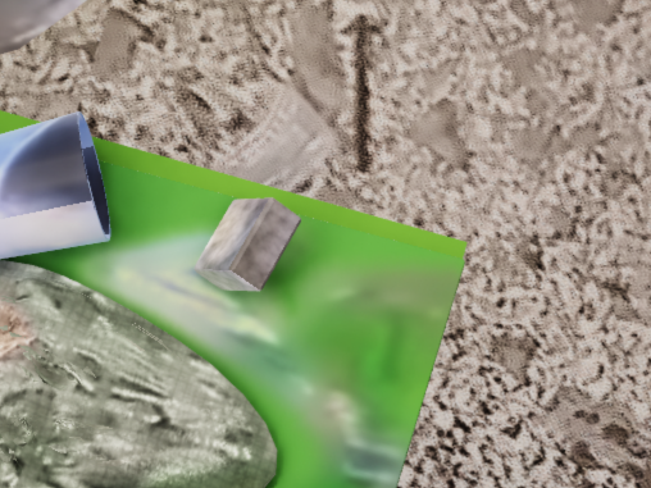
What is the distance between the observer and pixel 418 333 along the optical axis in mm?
1464

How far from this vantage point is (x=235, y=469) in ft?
4.647

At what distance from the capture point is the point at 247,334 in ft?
4.807

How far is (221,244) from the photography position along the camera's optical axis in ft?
4.745

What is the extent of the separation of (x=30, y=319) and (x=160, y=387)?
10.6cm

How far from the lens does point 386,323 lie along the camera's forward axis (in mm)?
1467

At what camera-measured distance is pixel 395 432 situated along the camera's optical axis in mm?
1443

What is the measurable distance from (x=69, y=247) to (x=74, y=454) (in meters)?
0.163

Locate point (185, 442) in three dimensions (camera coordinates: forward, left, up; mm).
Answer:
(1416, 98, -139)

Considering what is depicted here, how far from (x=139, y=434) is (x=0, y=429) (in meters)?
0.098

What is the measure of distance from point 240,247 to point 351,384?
13.2 cm

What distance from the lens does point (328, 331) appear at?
1466 mm

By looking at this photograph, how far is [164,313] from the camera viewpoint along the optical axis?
4.825ft

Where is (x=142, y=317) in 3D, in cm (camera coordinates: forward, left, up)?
(147.0, 13.3, -5.3)
